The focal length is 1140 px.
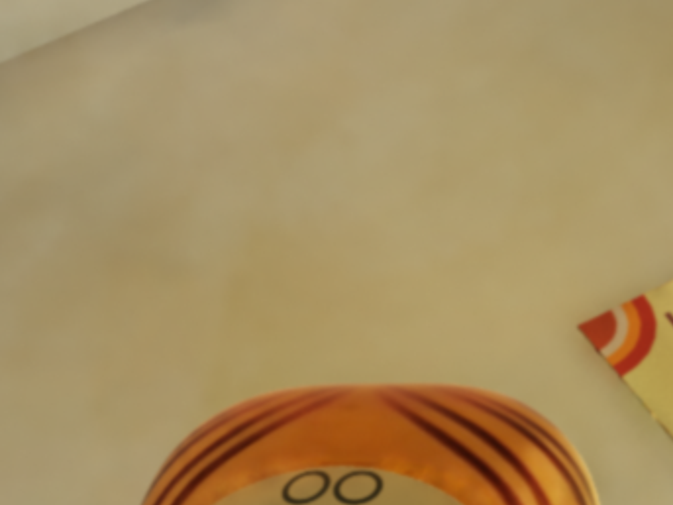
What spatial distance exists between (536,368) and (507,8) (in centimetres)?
16.1

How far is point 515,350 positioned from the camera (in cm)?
30.0

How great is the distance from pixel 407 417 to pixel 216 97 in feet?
0.774

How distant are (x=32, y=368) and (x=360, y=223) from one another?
0.105 meters

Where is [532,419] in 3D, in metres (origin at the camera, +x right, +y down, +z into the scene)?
(0.032, 0.027, 0.186)

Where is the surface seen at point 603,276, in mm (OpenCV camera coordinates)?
(73, 7, 313)

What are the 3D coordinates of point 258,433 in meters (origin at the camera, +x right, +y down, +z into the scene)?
(-0.013, 0.030, 0.187)

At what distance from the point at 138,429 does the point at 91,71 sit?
171 millimetres

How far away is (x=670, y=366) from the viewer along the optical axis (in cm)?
28.4

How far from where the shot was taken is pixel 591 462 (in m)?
0.272

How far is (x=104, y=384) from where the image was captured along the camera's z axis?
0.316 metres

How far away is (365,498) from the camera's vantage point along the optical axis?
16.5cm

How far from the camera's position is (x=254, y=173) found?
0.368 meters

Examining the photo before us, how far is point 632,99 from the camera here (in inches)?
14.23

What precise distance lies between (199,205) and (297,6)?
0.350 ft

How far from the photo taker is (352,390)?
19.8cm

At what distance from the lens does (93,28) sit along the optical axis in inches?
17.53
